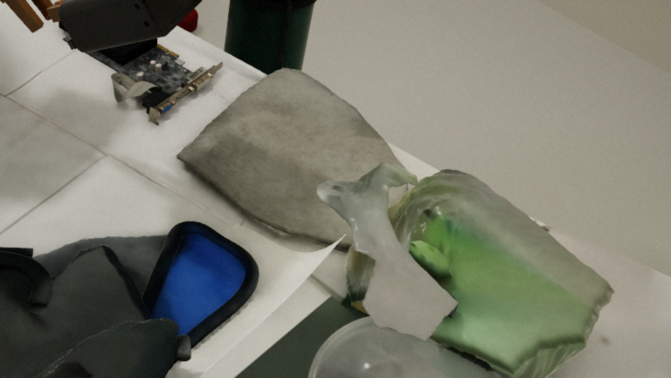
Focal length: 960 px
### quick check: point 199,247 or the graphics card board at 155,74 closer to cam?
Point 199,247.

### What is the depth value of point 41,328? Roughly is fine. Say it as you would aloud.
Seventy-five centimetres.

### Which of these is closer to the viewer: point 175,328 or point 311,100?
Point 175,328.

### What's the distance from my viewpoint to point 180,340? Roughly is fine. Say it as you would aloud.
Seventy centimetres.

### How far is point 463,267 from where the picture was taken? Roughly is fine. Say it as you would aloud.
Seventy-eight centimetres.

### What's the spatial distance between point 311,100 and the graphics card board at 155,74? Roughly is fine. Say it as you would aloud.
Seventeen centimetres.

### From the camera's point of view, is point 29,297 more than 53 centimetres away?
Yes.

